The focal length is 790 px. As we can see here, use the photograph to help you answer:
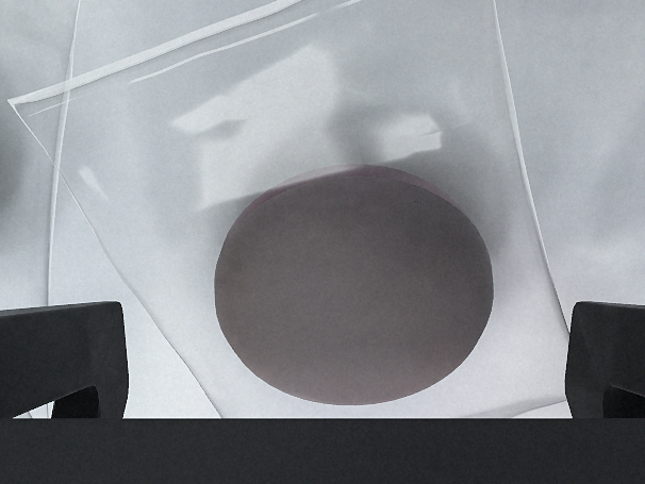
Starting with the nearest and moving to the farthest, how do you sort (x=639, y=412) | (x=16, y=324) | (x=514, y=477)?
(x=514, y=477) < (x=16, y=324) < (x=639, y=412)

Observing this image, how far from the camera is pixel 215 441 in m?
0.031

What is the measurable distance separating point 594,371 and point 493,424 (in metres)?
0.077

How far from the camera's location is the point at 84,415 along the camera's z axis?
0.099m

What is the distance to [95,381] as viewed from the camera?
0.097 metres

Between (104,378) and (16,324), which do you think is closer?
(16,324)

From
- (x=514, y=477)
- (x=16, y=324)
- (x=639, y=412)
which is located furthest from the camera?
(x=639, y=412)

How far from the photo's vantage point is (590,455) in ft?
0.099

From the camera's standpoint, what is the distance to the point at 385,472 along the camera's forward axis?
0.030 meters

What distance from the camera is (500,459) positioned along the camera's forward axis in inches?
1.19

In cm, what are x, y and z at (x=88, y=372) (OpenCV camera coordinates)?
(-2.8, 1.6, 9.5)

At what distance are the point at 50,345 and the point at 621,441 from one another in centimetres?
6.6

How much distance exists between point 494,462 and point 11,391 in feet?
0.187

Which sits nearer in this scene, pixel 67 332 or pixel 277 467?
pixel 277 467

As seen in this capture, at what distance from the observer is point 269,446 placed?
0.101 feet

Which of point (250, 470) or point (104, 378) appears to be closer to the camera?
point (250, 470)

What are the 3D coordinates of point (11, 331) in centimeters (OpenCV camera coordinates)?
(-2.9, 0.8, 7.4)

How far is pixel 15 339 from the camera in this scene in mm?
75

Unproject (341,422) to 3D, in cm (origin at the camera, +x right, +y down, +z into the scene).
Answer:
(0.1, 0.7, 3.2)

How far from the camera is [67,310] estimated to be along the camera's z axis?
0.088 m
